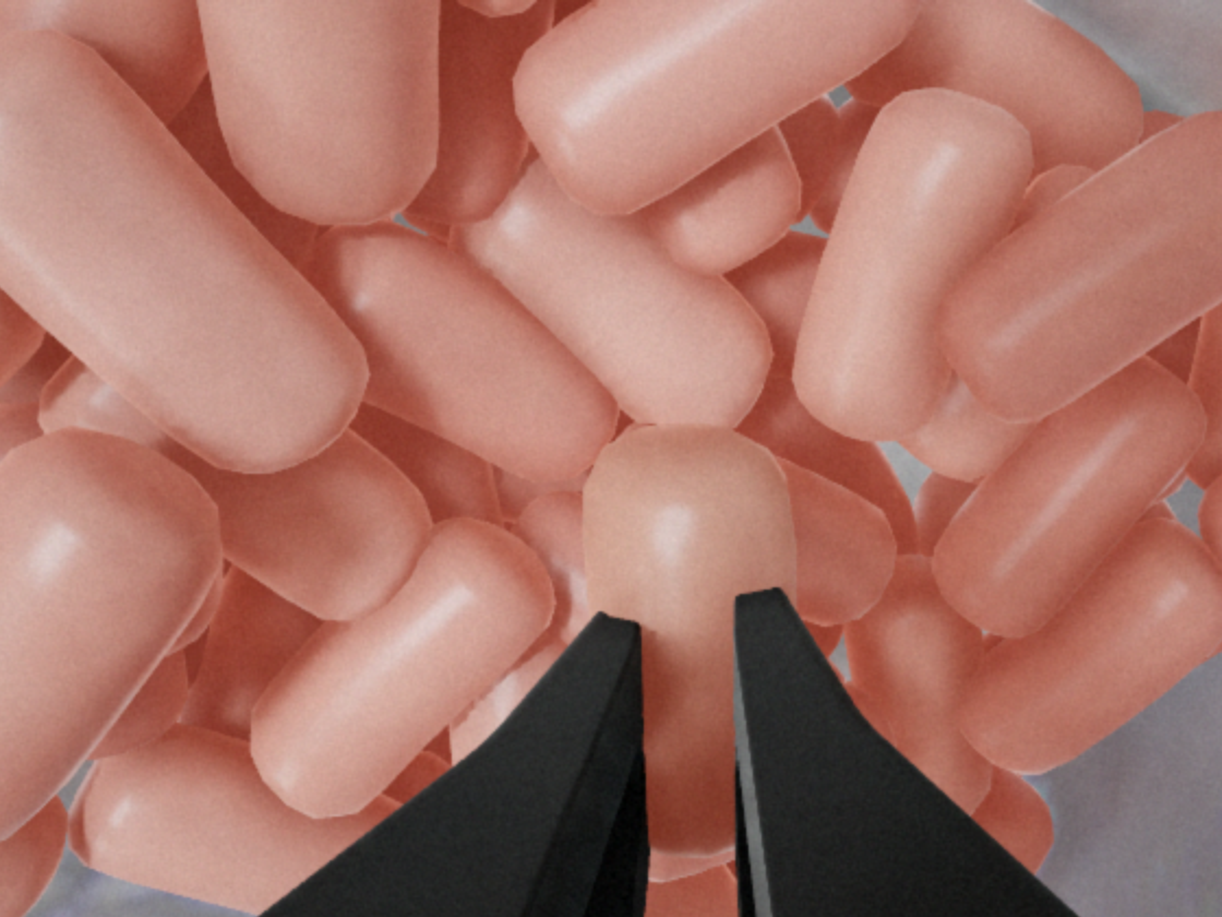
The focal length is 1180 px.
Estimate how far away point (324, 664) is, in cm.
13.1
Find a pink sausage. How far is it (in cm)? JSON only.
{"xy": [25, 208], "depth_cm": 8.9}
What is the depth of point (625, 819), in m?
0.101
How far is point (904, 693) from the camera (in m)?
0.159
